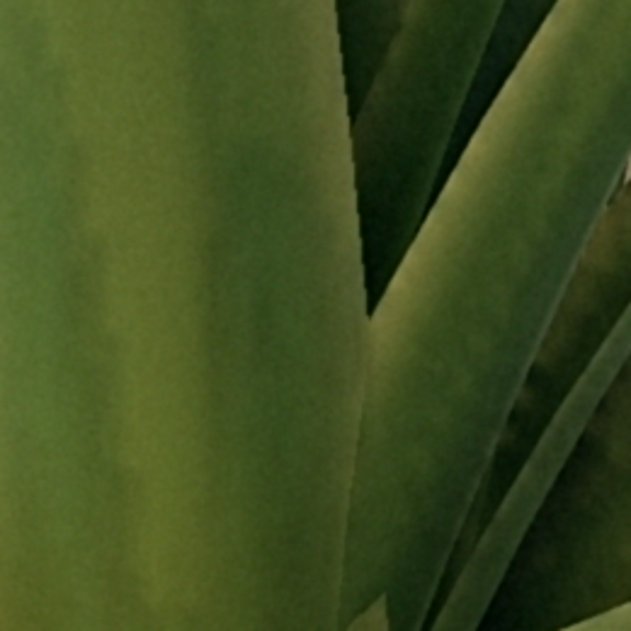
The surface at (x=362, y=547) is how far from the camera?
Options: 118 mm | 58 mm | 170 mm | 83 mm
58 mm
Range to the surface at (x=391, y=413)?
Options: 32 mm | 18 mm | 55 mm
55 mm
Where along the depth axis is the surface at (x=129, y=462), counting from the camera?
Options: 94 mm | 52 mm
52 mm
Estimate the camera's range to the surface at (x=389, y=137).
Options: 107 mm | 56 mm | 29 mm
56 mm
